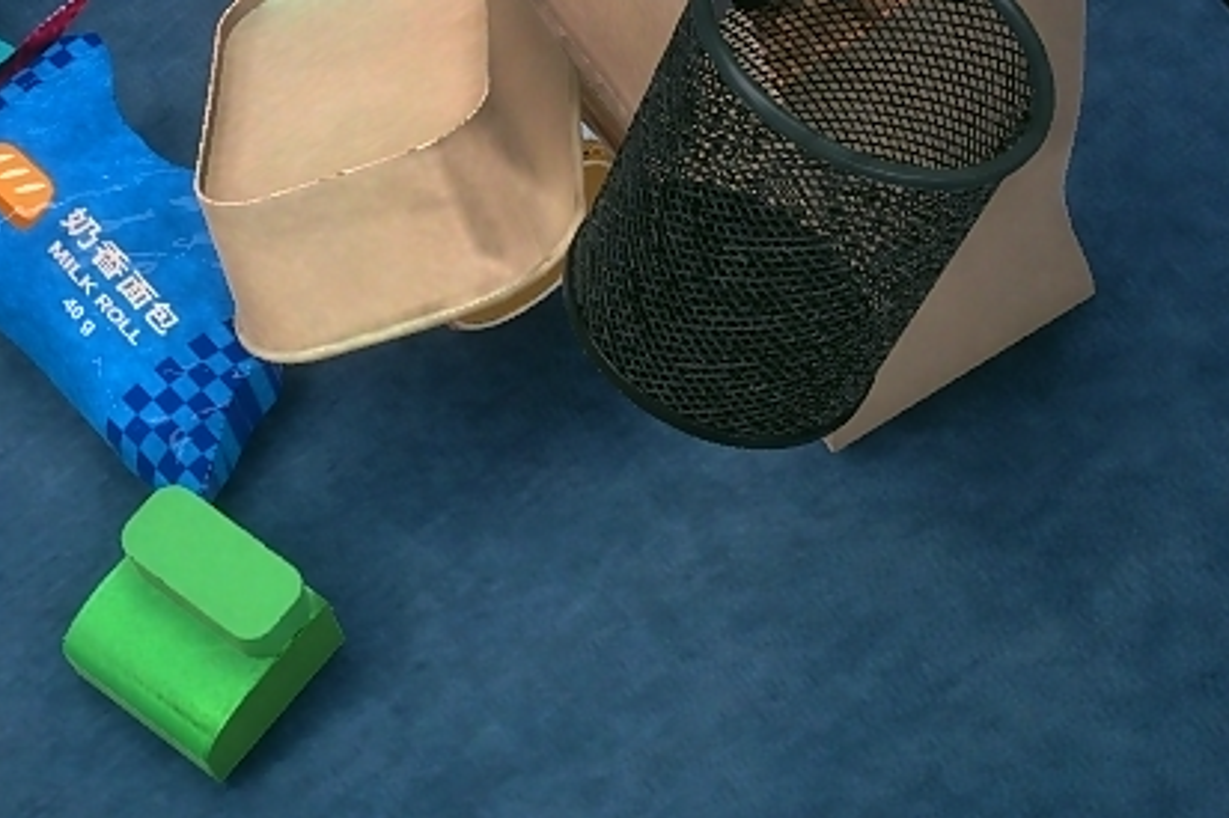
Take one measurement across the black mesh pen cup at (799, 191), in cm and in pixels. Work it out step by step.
Actual size ≈ 7.8 cm
Opposite edges: (637, 113), (948, 264)
Apparent size = √((948 − 637)² + (264 − 113)²) = 346 px
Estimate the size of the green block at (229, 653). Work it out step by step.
Actual size ≈ 7.1 cm
Opposite edges: (116, 566), (291, 701)
Apparent size = √((291 − 116)² + (701 − 566)²) = 221 px
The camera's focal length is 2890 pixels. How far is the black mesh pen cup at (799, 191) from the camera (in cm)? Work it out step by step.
Distance from the camera = focal length × actual size ÷ apparent size = 2890 × 7.8 ÷ 346 = 65.2 cm
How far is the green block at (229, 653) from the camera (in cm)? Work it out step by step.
Distance from the camera = focal length × actual size ÷ apparent size = 2890 × 7.1 ÷ 221 = 92.8 cm
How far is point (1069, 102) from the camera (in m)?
0.863
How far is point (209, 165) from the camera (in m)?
0.906
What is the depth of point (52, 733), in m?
0.946
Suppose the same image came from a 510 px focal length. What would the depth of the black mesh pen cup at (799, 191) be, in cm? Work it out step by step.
Distance from the camera = focal length × actual size ÷ apparent size = 510 × 7.8 ÷ 346 = 11.5 cm
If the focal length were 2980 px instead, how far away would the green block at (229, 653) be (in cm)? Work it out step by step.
Distance from the camera = focal length × actual size ÷ apparent size = 2980 × 7.1 ÷ 221 = 95.7 cm
